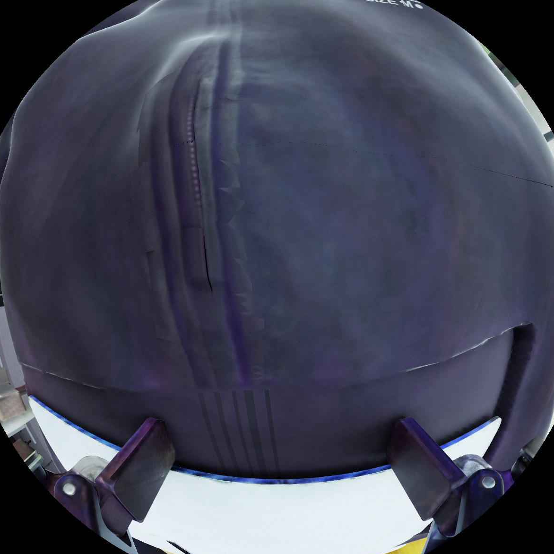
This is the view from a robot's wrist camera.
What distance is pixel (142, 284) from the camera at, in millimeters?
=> About 57 mm
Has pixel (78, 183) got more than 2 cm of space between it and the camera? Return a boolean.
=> True
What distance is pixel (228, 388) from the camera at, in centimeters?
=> About 6.0 cm
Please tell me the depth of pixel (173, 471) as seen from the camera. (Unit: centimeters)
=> About 5.3 cm
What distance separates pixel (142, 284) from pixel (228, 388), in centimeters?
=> About 4.2 cm
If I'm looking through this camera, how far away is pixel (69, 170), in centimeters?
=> About 5.1 cm
